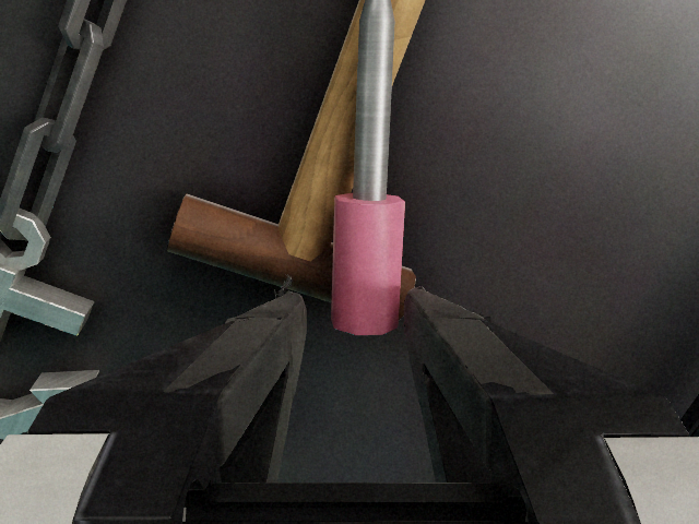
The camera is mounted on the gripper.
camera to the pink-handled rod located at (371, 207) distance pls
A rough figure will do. 0.15 metres
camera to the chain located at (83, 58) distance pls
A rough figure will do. 0.15 metres
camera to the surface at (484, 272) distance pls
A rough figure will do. 0.19 metres
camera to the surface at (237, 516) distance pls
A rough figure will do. 0.09 metres
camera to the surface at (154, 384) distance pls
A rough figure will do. 0.09 metres
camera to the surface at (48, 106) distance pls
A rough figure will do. 0.16 metres
